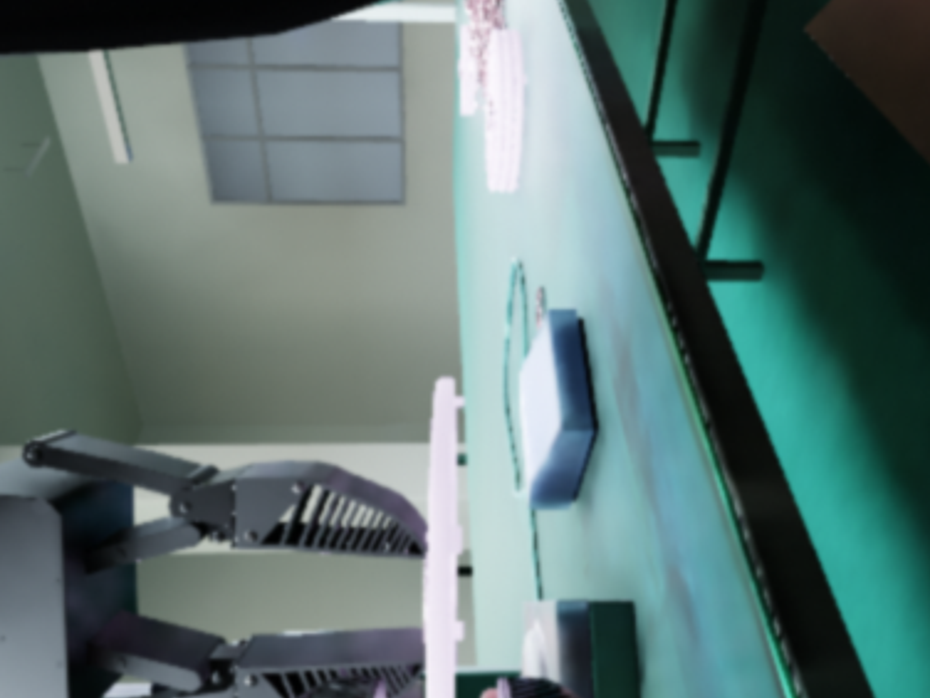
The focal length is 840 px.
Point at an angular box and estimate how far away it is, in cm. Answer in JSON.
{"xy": [565, 461], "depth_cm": 42.7}
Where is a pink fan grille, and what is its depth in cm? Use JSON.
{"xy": [436, 624], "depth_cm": 20.3}
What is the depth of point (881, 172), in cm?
154.2
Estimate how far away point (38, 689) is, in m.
0.249
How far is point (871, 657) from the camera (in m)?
1.581
